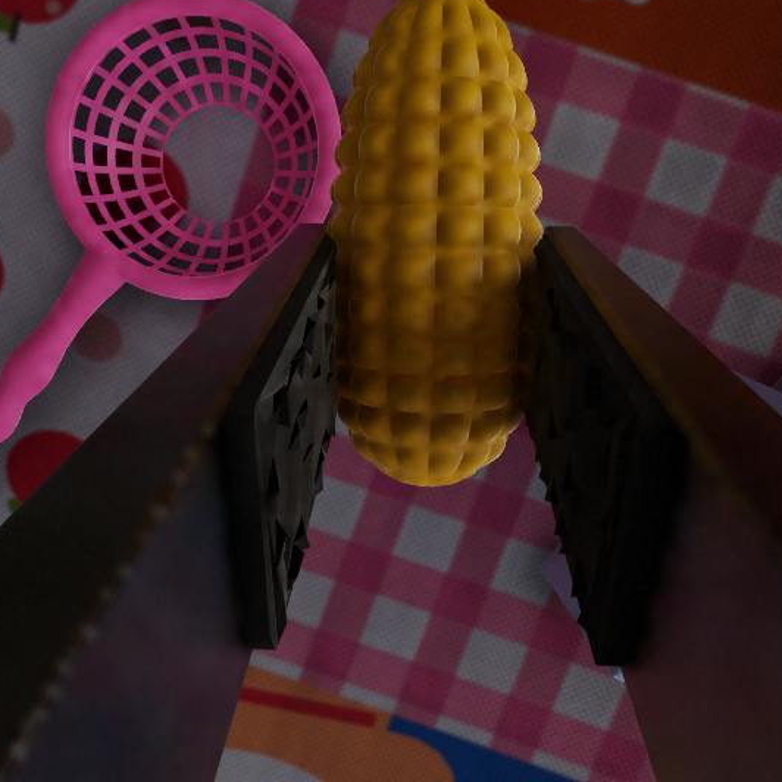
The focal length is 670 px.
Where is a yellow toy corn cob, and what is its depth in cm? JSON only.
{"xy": [437, 280], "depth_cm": 7.6}
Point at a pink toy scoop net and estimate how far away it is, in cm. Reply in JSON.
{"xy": [108, 272], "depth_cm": 16.1}
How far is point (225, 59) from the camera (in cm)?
17.1
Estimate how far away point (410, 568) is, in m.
0.19
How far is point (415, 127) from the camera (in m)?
0.07
